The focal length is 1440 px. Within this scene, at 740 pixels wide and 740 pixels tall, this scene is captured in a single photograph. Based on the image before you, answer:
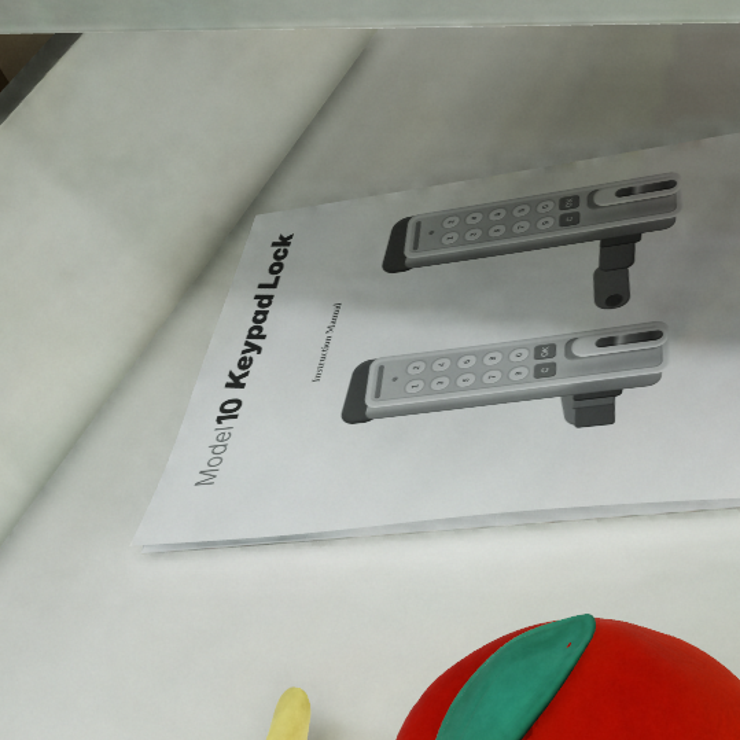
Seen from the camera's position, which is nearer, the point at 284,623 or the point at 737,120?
the point at 284,623

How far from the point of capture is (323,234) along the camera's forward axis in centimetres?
48.6

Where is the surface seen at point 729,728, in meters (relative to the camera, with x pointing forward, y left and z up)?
(0.241, -0.062, -0.061)

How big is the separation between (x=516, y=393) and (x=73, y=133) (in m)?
0.160

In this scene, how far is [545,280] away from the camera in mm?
428

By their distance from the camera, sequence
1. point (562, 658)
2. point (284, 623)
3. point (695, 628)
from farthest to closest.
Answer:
1. point (284, 623)
2. point (695, 628)
3. point (562, 658)

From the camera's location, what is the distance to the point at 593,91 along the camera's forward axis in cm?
48.9

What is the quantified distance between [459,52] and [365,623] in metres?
0.250

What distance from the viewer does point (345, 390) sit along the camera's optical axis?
1.399ft

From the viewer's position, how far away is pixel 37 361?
1.462 ft

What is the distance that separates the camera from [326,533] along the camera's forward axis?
392 millimetres

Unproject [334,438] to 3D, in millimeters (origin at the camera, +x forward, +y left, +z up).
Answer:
(413, 10, -20)

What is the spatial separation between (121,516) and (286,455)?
0.180 ft

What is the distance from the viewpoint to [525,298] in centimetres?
42.6

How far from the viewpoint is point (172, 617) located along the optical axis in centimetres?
39.4

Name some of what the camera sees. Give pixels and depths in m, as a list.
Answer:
- paper manual (385, 341): 0.436 m

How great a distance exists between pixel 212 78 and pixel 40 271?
0.098m
